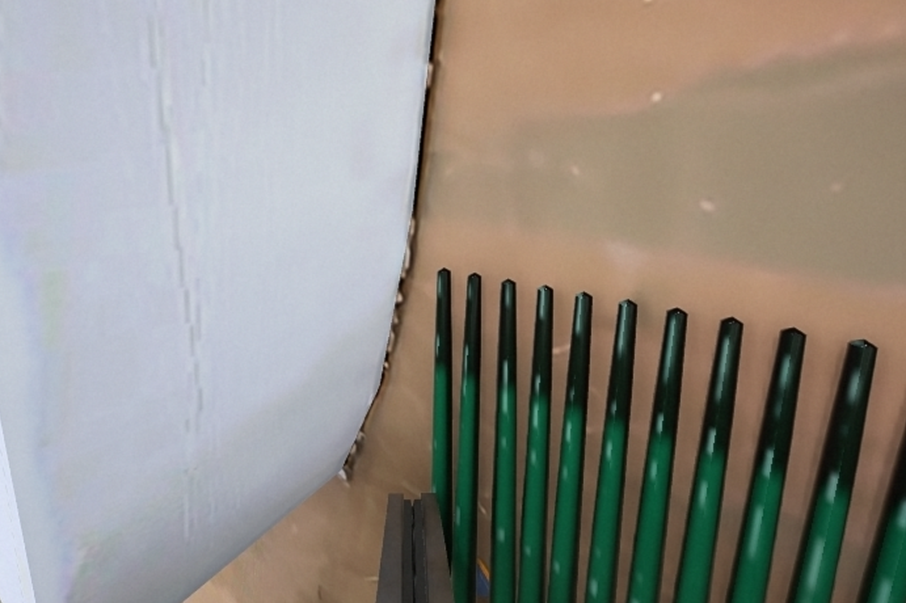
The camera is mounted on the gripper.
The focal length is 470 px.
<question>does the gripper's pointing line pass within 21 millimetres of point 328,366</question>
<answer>no</answer>
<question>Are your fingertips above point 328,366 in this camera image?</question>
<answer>no</answer>
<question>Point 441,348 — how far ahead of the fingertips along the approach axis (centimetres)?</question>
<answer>0.6 centimetres</answer>
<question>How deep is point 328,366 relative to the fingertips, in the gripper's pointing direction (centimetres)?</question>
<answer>0.6 centimetres</answer>
